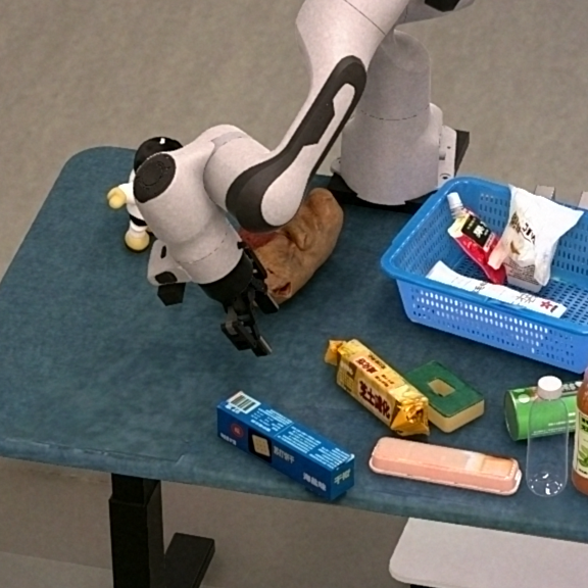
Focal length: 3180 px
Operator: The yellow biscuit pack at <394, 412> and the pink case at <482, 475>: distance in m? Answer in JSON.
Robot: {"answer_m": 0.16}
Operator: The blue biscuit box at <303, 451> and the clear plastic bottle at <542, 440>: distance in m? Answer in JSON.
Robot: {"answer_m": 0.32}
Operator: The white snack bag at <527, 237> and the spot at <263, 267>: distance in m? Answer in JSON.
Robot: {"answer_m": 0.42}
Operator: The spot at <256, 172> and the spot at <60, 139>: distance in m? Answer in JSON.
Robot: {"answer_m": 2.20}
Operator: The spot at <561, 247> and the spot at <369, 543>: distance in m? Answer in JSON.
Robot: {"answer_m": 0.88}
